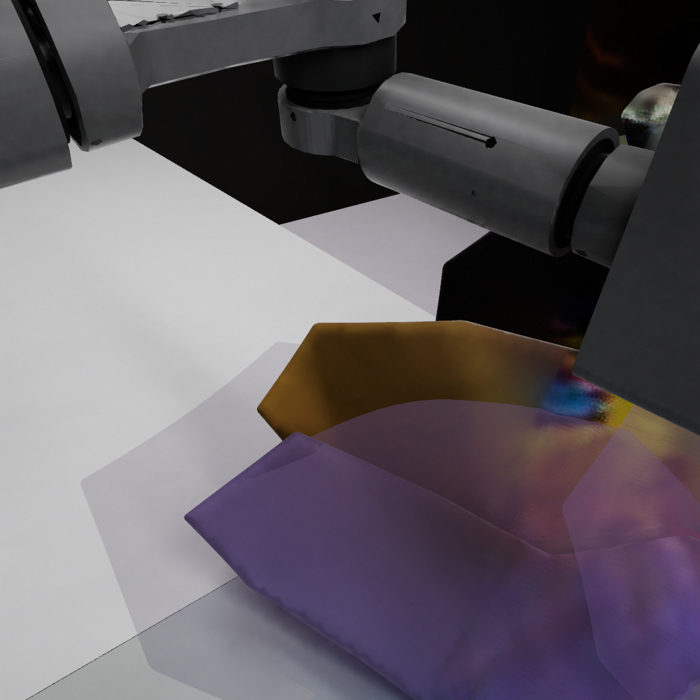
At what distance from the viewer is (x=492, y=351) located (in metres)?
0.313

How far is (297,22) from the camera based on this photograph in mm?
185

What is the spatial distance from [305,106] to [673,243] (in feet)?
0.445

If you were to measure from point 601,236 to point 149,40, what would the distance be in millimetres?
139

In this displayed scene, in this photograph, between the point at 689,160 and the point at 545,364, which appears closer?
the point at 689,160

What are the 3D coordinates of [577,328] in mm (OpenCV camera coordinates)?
(141, -13, 364)

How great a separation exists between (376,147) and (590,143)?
0.232 ft

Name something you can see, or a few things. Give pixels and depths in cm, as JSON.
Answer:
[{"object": "cloth", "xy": [415, 355], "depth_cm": 31.5}]

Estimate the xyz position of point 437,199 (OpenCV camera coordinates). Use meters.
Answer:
(0.029, -0.051, 0.197)

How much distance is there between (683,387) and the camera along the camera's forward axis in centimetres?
15.9

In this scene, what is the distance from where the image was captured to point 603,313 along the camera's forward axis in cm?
16.6

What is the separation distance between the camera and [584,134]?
0.165 metres

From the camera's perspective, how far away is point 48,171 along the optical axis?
0.169 m

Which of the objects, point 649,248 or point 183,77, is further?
point 183,77

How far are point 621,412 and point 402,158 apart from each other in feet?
0.683

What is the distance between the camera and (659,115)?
62.2cm

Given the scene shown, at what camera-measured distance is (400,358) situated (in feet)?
1.038
